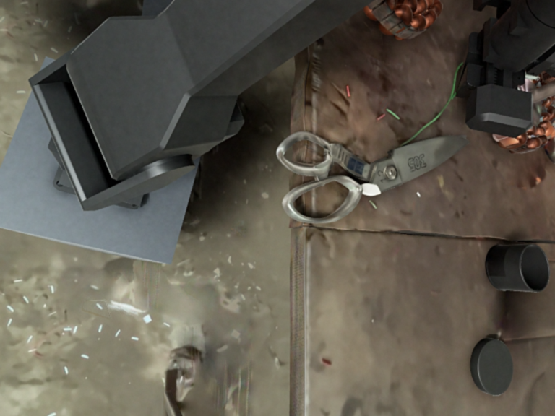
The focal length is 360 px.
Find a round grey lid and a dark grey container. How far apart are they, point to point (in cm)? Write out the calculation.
Round grey lid: at (490, 376), depth ≈ 42.1 cm
Dark grey container: at (509, 269), depth ≈ 43.1 cm
Gap in the image plane ≈ 12.9 cm
Depth gap = 43.1 - 42.1 = 1.0 cm
Distance = sqrt(gap in the image plane^2 + depth gap^2) = sqrt(12.9^2 + 1.0^2) = 12.9 cm
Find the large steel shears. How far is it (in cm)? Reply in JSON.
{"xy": [391, 171], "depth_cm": 39.6}
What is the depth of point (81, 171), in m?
0.213
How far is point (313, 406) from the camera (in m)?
0.335
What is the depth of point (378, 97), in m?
0.426
